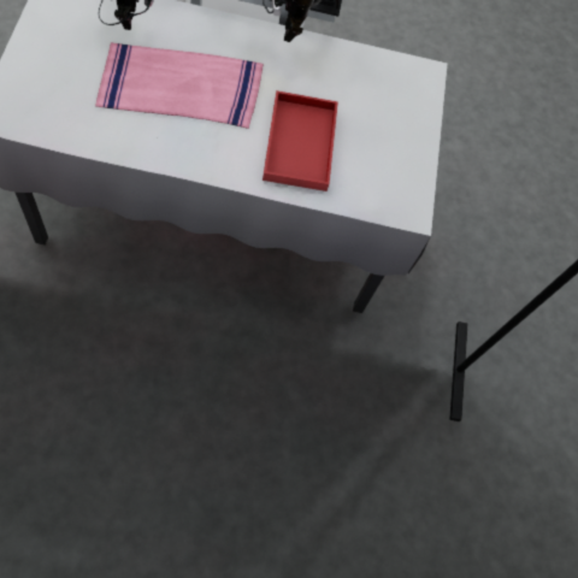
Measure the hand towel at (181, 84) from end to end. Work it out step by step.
Actual size: about 47.7 cm
Edge pixels: (103, 73), (257, 95)
Size in the image = sqrt((257 - 103)^2 + (95 - 73)^2) = 156 px
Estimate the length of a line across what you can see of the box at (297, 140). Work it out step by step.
Actual size: about 19.6 cm
Edge pixels: (269, 136), (333, 145)
Size in the image = sqrt((333 - 269)^2 + (145 - 136)^2) = 65 px
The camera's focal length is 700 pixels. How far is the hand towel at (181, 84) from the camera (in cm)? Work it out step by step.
Distance from the camera = focal length * actual size / size in the image = 700 * 47.7 / 156 = 214.0 cm
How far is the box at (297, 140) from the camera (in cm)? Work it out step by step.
Distance from the camera = focal length * actual size / size in the image = 700 * 19.6 / 65 = 211.1 cm
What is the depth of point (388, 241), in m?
2.125
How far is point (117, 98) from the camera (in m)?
2.123
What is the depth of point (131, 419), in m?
2.469
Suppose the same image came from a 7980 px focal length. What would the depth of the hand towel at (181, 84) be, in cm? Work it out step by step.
Distance from the camera = focal length * actual size / size in the image = 7980 * 47.7 / 156 = 2440.0 cm
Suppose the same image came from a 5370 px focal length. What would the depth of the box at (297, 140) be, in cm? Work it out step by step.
Distance from the camera = focal length * actual size / size in the image = 5370 * 19.6 / 65 = 1619.3 cm
